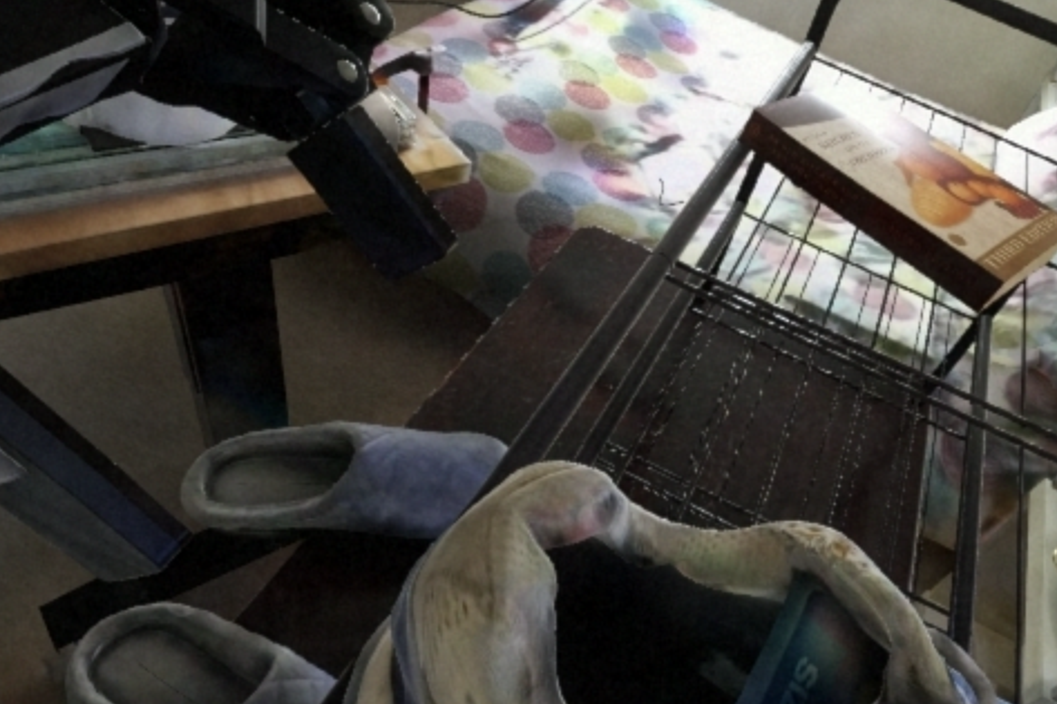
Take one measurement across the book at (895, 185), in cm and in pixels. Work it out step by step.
Actual size ≈ 20.5 cm
Endpoints: (766, 105), (1033, 272)
Size in the image = √((1033 − 766)² + (272 − 105)²) = 315 px
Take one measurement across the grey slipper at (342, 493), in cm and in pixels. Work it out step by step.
Actual size ≈ 9.1 cm
Endpoints: (340, 538), (346, 422)
Size in the image = √((346 − 340)² + (538 − 422)²) = 116 px
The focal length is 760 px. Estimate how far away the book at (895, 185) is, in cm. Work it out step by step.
Distance = focal length × actual size / size in the image = 760 × 20.5 / 315 = 49.5 cm
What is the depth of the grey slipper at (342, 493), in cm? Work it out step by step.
Distance = focal length × actual size / size in the image = 760 × 9.1 / 116 = 59.6 cm
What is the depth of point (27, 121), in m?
0.134
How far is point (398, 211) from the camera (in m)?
0.177
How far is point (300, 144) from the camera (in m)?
0.173
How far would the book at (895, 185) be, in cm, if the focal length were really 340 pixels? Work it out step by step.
Distance = focal length × actual size / size in the image = 340 × 20.5 / 315 = 22.1 cm
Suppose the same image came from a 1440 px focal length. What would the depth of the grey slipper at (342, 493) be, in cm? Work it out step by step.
Distance = focal length × actual size / size in the image = 1440 × 9.1 / 116 = 113.0 cm
